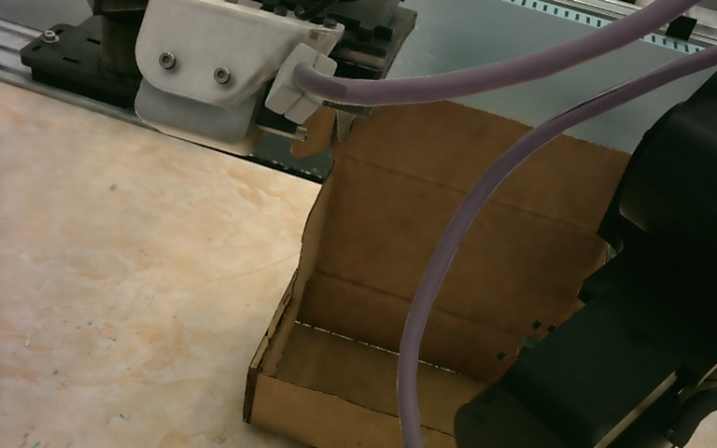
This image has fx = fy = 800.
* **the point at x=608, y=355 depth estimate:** 263 millimetres
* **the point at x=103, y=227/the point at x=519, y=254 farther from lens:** the point at x=103, y=227
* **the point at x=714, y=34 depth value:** 1083 millimetres
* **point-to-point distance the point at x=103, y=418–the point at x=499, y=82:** 364 millimetres
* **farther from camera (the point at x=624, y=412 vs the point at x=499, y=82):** the point at x=624, y=412
